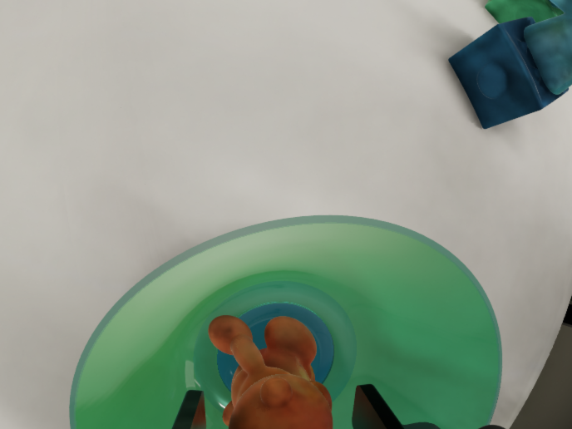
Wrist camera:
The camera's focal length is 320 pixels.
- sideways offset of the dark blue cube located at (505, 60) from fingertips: Right 135 mm.
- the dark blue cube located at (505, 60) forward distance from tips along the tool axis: 15 mm.
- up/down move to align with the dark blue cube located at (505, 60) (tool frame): Up 165 mm.
